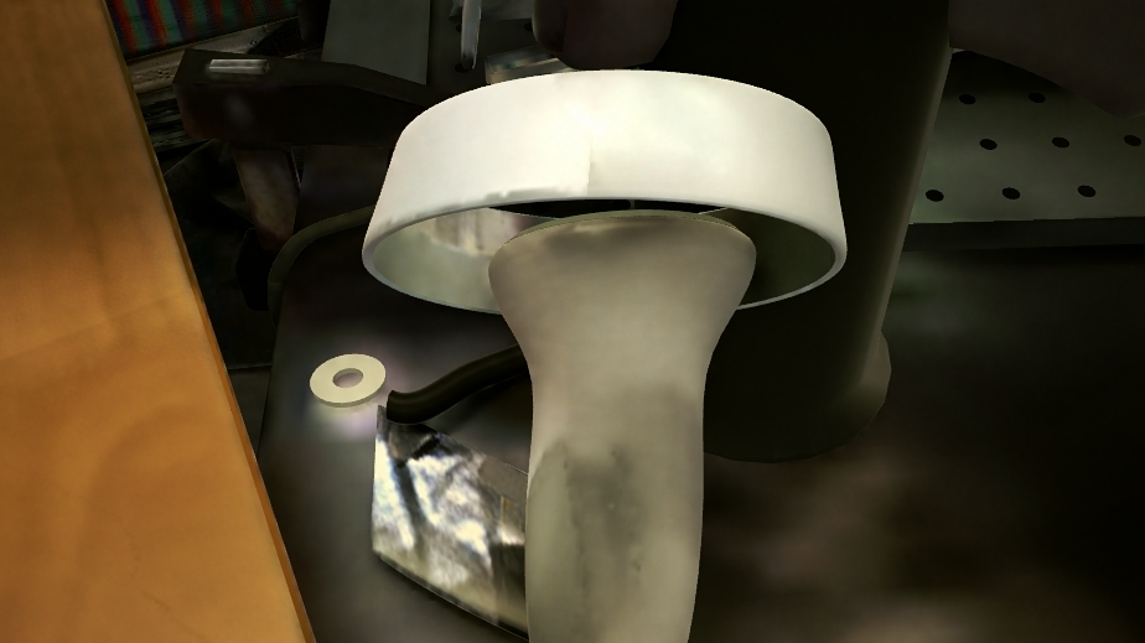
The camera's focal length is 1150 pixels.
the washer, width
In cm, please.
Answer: About 2.2cm
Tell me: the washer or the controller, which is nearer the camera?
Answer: The controller
